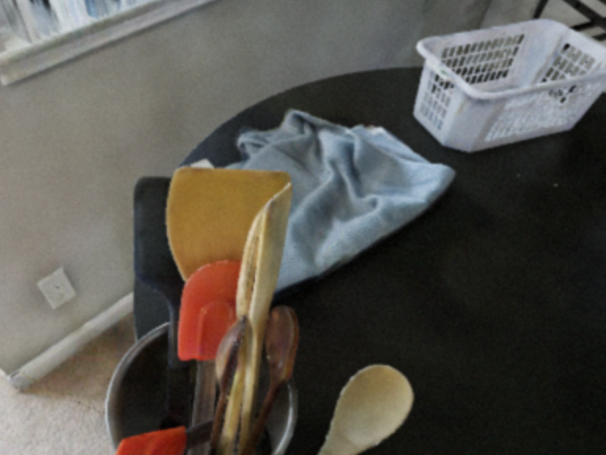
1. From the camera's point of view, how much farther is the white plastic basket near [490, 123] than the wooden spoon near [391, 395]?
367 mm.
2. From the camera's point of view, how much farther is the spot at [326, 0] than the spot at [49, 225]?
430 mm.
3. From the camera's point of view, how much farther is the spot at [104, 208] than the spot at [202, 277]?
744 mm.
